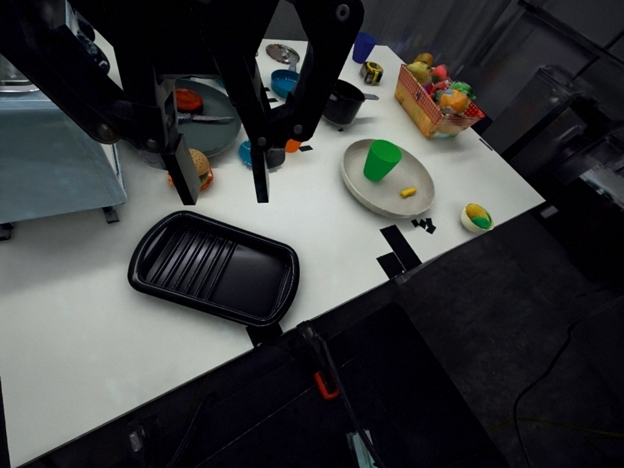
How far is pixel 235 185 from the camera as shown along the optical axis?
0.550 metres

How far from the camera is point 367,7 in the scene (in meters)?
1.294

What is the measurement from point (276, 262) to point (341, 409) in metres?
0.247

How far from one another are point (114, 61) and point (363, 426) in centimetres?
93.5

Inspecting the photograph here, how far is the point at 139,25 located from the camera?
89 millimetres

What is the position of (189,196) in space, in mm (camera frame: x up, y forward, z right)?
(22, 155, -72)

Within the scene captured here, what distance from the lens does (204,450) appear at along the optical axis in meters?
0.314

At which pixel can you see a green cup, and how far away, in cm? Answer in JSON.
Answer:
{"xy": [388, 152], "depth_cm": 64.9}

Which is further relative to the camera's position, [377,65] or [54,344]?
[377,65]

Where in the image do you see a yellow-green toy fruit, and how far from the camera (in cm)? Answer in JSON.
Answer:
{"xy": [421, 75], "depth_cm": 85.9}

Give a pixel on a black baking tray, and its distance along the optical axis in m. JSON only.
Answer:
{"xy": [167, 256], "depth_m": 0.433}

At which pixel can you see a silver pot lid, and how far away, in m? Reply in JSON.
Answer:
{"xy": [285, 54], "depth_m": 0.864}

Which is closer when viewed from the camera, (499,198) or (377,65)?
(499,198)

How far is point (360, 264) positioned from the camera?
530mm

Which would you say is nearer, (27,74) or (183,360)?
(27,74)

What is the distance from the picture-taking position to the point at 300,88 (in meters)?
0.120

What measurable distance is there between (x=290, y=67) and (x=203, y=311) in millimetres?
768

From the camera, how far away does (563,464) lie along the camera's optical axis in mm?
1183

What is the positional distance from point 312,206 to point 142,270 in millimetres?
334

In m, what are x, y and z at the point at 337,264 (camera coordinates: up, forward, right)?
(-0.059, 0.516, 0.050)

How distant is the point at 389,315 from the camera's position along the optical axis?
47.0 cm
